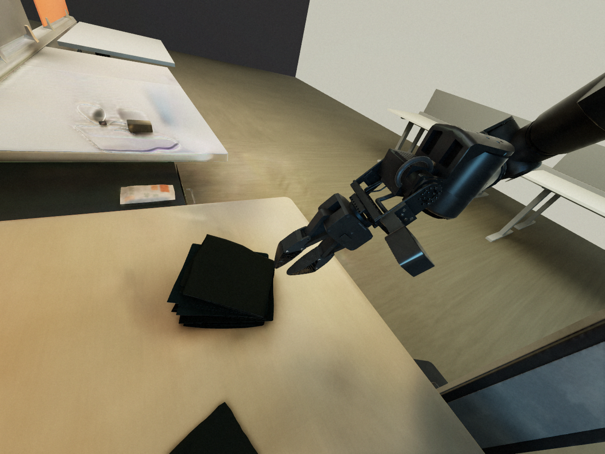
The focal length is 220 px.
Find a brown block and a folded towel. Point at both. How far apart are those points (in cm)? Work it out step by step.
Brown block: pixel (148, 128), depth ≈ 91.8 cm
Folded towel: pixel (225, 267), depth ≈ 46.6 cm
Difference in the image plane ≈ 67.8 cm
Depth difference = 91.8 - 46.6 = 45.2 cm
Straight-line distance = √(difference in the image plane² + depth difference²) = √(67.8² + 45.2²) = 81.5 cm
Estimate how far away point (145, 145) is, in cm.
84.7
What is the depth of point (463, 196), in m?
0.327
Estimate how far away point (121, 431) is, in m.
0.303
